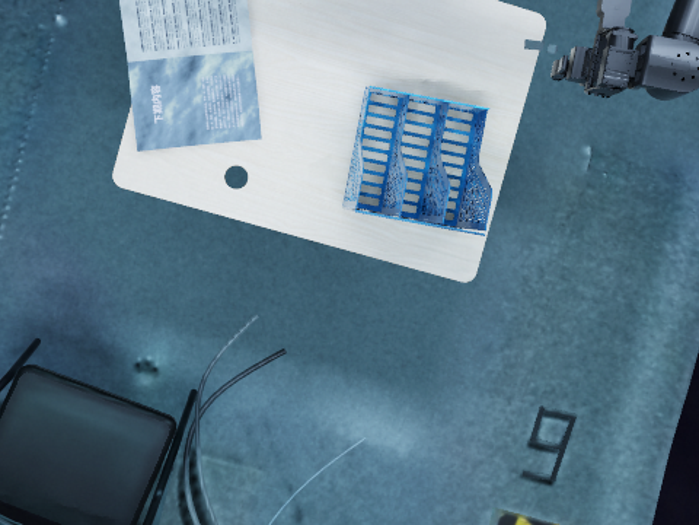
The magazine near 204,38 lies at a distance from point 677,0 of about 0.97 m.
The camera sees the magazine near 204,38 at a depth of 2.12 m.
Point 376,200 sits 2.18 m from the camera.
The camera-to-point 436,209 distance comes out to 2.00 m.
